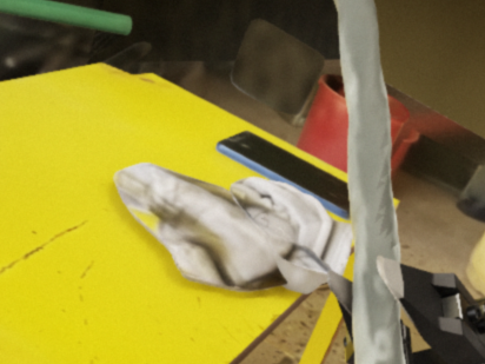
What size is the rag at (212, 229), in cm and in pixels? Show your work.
Physical size: about 17.1 cm
Endpoints: (135, 219), (350, 248)
Size in pixels = sqrt((350 - 135)^2 + (248 - 219)^2) = 217 px
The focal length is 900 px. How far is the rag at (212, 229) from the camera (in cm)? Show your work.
Depth = focal length * physical size / size in pixels = 900 * 17.1 / 217 = 70.9 cm
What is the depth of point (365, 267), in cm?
25.1
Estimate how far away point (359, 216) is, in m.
0.262
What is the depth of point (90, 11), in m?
1.302
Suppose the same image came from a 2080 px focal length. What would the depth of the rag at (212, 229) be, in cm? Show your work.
Depth = focal length * physical size / size in pixels = 2080 * 17.1 / 217 = 163.9 cm
